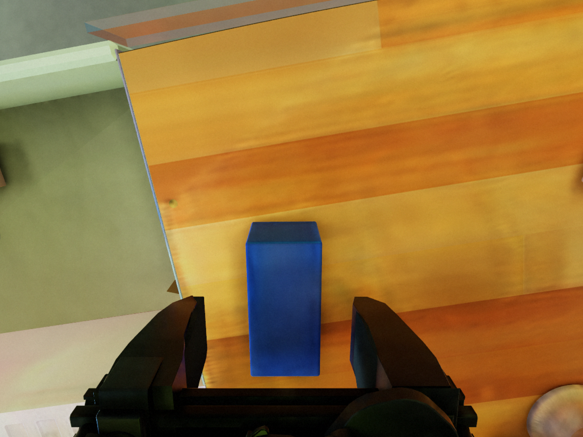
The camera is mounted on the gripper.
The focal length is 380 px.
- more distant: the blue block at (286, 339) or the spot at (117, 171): The spot at (117, 171).
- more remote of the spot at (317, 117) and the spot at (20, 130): The spot at (20, 130).
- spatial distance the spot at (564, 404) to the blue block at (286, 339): 151 mm.
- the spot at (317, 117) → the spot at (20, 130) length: 212 mm.
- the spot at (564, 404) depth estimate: 195 mm.
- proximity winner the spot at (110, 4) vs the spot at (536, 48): The spot at (536, 48).
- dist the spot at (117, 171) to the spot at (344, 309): 179 mm.
